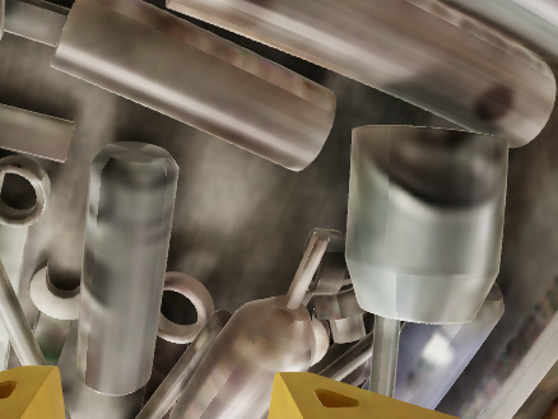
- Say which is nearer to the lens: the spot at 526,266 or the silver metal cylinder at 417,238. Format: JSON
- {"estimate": "silver metal cylinder at 417,238"}
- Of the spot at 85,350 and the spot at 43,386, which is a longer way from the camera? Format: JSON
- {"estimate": "spot at 85,350"}
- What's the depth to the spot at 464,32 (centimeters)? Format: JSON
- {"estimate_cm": 12.7}
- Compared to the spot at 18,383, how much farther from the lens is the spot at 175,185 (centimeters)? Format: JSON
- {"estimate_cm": 6.1}
